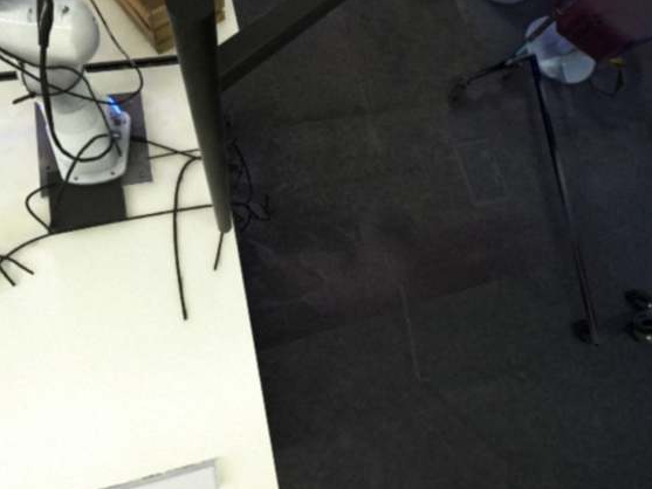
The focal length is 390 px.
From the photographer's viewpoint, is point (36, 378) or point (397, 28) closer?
point (36, 378)

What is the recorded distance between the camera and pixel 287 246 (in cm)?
172.5

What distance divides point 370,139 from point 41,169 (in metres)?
1.421

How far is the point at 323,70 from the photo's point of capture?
1.934 metres

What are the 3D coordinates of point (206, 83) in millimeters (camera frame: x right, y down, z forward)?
(-108, -145, 334)

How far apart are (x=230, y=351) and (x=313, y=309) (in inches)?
32.79

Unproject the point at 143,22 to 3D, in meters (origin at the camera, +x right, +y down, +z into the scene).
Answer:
(-0.463, -0.562, 0.921)

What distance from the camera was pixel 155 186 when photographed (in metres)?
0.914

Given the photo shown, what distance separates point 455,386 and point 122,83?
67.14 inches

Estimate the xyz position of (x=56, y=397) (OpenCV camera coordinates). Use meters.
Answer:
(-0.563, 0.317, 0.793)

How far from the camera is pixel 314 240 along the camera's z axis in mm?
1757

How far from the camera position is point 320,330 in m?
1.688

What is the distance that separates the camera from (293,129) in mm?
1837

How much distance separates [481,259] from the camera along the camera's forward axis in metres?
1.919

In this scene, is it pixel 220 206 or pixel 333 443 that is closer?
pixel 220 206

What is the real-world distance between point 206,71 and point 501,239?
190.2 cm

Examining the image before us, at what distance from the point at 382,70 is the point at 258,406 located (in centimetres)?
175.7

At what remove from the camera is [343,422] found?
164.0 centimetres

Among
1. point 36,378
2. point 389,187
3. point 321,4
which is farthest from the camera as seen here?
point 389,187

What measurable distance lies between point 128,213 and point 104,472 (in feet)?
1.789

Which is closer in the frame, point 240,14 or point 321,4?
point 321,4

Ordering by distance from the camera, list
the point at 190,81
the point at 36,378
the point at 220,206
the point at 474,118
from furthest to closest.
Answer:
the point at 474,118, the point at 36,378, the point at 220,206, the point at 190,81

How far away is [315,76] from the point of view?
6.290ft
